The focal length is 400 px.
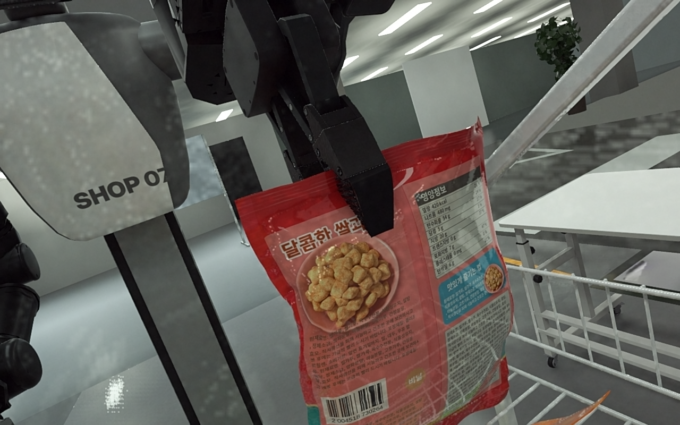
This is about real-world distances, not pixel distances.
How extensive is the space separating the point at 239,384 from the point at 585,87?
0.95 meters

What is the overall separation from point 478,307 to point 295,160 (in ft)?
0.53

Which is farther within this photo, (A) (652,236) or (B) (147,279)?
(A) (652,236)

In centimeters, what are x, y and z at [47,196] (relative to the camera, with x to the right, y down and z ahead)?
(-46.1, -2.5, 62.2)

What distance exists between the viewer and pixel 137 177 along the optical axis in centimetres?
65.7

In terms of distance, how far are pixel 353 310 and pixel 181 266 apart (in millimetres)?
761

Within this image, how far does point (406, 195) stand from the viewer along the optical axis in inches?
9.41

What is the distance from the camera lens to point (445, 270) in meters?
0.25

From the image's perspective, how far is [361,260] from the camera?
0.726 ft

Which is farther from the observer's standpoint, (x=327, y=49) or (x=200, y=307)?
(x=200, y=307)

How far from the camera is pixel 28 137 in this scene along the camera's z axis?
0.59 metres

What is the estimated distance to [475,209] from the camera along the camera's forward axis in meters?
0.27

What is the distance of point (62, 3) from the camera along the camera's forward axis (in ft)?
2.00

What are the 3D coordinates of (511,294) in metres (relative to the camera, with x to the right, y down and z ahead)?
(0.127, 0.061, 0.292)

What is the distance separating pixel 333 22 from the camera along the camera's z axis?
0.24 metres

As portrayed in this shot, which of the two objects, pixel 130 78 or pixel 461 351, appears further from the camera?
pixel 130 78

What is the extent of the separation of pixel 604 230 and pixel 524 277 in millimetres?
1051
